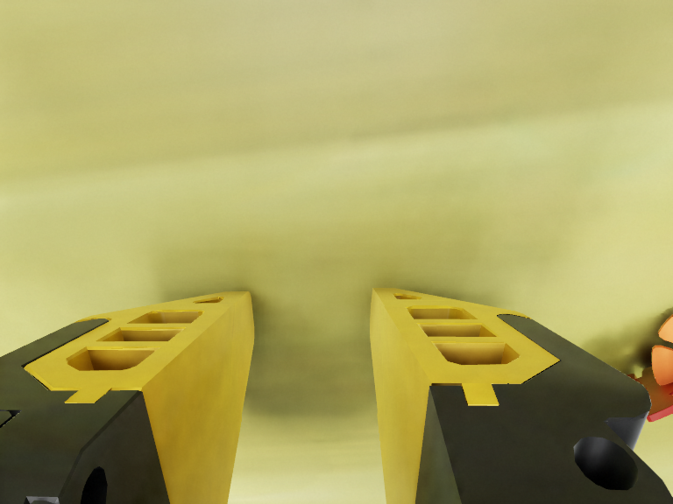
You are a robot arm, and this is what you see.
What's the left-right and up-down distance between where the gripper is pointing and the point at (273,498) (mm)? Leave out the unit. Count right and down as positive.

-21, +123

Is the point at (315,495) positioned less than 70 millimetres from the arm's fingertips? Write 1 for yes and 0 for no.

0

How far apart are the jaw tips and the point at (373,435) (mm)? Leave out the unit.

71

Would the gripper still be short of the point at (273,498) after advancing 18 millimetres in the direction it points? Write 1 for yes and 0 for no.

1

